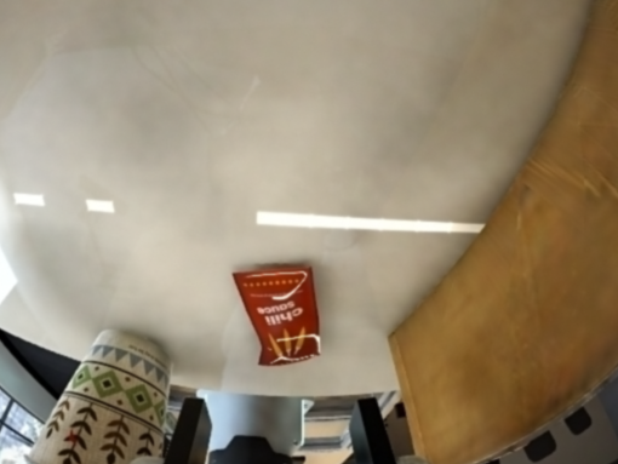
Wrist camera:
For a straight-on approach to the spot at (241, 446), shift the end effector 0.05 meters to the left and 0.27 meters down.
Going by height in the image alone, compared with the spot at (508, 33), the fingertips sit lower.
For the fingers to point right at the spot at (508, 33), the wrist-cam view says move up.
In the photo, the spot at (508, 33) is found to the right of the gripper.
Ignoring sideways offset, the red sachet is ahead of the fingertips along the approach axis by 0.05 meters.
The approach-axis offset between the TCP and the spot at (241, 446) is 0.12 meters.
